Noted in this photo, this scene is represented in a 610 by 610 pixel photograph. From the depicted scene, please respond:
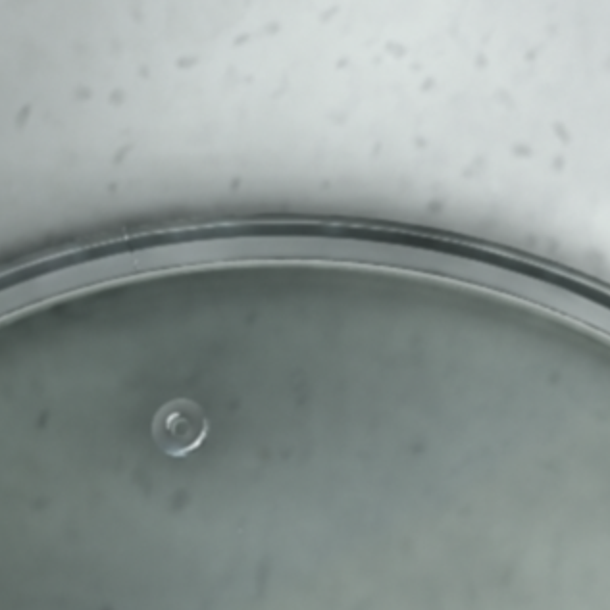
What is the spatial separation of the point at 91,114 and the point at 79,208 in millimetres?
17

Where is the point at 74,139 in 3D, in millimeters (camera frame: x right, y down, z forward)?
(-42, -30, 256)

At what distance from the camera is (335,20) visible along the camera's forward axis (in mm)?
253

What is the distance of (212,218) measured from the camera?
23.9cm

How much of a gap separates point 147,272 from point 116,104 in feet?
0.109

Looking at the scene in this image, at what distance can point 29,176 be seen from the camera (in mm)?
257

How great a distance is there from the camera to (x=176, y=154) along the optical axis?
25.5 cm

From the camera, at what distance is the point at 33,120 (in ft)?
0.842

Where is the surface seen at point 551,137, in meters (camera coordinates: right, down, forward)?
(0.045, -0.031, 0.250)

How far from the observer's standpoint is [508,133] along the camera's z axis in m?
0.251

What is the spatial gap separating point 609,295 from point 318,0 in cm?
7.6

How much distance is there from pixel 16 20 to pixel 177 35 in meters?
0.030

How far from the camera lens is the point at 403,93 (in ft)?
0.826

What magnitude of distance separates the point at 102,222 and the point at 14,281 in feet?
0.068

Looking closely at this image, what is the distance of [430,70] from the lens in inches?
9.90

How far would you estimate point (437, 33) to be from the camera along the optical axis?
251 millimetres

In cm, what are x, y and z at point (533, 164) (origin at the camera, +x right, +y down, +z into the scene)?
(4.2, -2.6, 25.1)

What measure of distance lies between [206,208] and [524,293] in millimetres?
61
